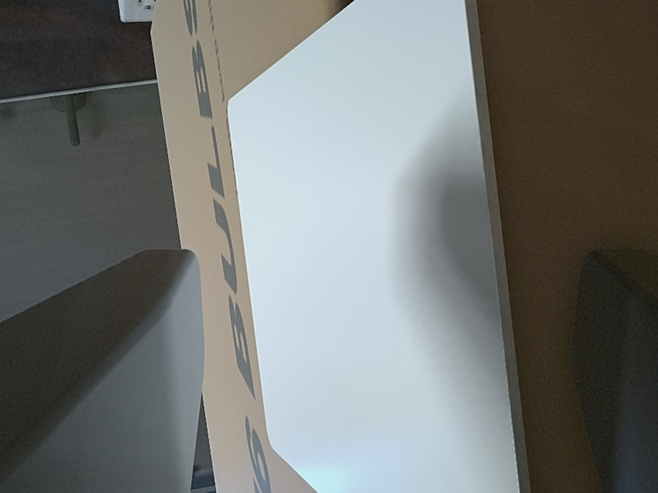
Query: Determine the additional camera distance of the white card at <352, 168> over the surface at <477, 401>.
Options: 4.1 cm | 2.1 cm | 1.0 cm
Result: 2.1 cm
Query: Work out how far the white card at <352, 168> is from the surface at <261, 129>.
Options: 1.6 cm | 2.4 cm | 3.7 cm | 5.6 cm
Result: 3.7 cm
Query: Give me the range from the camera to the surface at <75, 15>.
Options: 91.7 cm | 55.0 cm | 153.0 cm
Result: 91.7 cm
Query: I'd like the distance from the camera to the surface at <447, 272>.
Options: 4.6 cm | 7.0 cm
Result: 7.0 cm
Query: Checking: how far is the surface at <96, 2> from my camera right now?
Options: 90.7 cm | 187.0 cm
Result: 90.7 cm
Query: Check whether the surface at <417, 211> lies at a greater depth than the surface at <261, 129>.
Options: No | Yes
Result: No
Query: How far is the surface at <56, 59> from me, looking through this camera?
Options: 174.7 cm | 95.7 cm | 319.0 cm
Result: 95.7 cm
